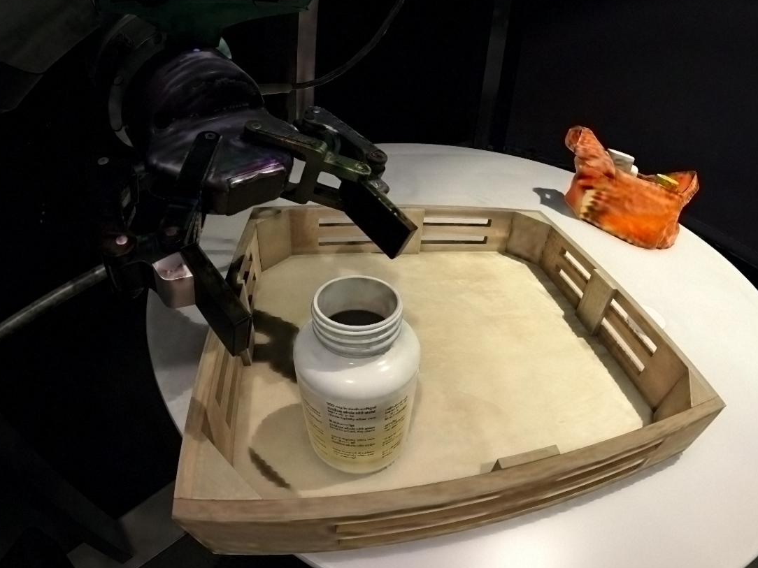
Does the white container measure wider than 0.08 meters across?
Nope
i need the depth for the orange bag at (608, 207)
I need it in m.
0.500 meters
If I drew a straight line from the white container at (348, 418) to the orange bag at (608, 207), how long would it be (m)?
0.507 meters
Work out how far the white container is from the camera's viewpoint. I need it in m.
0.144 meters
